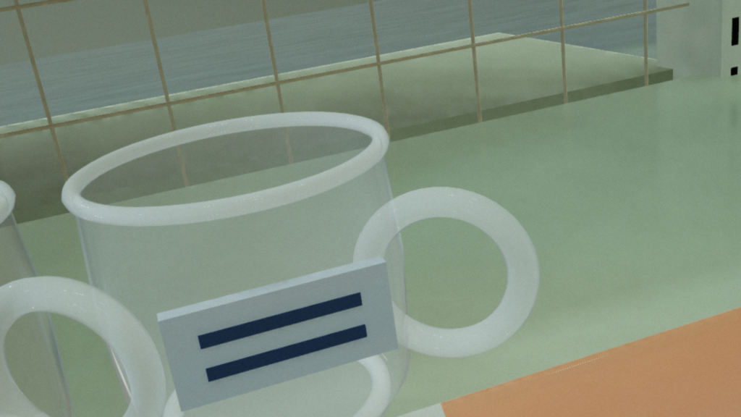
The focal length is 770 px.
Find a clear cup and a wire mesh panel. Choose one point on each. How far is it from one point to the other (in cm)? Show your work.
Clear cup: at (308, 295), depth ~ 16.7 cm
Wire mesh panel: at (562, 29), depth ~ 50.4 cm
Difference across the image ~ 19.4 cm
Depth difference = 50.4 - 16.7 = 33.7 cm
Distance = sqrt(difference across the image**2 + depth difference**2) = sqrt(19.4**2 + 33.7**2) = 38.9 cm
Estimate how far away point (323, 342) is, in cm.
17.1
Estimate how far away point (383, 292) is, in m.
0.17
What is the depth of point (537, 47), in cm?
72.1
